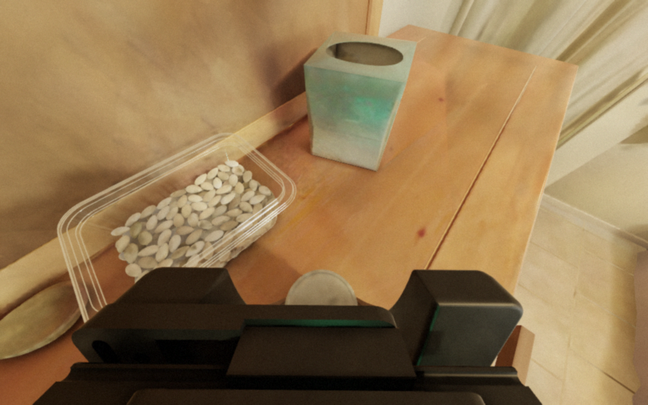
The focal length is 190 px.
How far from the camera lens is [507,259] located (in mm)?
230

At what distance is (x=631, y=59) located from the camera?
2.560ft

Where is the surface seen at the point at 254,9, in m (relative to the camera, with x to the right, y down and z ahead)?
(-0.080, -0.222, 0.222)

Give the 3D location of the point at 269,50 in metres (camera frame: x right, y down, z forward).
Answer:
(-0.073, -0.204, 0.259)

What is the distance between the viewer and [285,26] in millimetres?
258

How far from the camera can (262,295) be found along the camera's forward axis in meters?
0.21

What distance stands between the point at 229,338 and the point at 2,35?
251 mm

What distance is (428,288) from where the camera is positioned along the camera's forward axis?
44mm

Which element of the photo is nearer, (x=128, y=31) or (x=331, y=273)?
(x=331, y=273)

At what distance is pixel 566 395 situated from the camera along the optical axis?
810mm

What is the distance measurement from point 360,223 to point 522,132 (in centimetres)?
37.1

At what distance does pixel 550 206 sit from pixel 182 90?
6.628 feet

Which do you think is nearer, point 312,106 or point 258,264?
point 258,264

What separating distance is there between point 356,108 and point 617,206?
1.91 m

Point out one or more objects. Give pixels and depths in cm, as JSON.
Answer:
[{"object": "clear plastic container", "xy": [96, 219], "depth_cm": 19.3}, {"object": "teal tissue box", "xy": [357, 120], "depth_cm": 24.4}]

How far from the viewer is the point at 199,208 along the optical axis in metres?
0.21

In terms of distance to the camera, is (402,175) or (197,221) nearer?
(197,221)

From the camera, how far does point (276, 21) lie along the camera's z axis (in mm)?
246
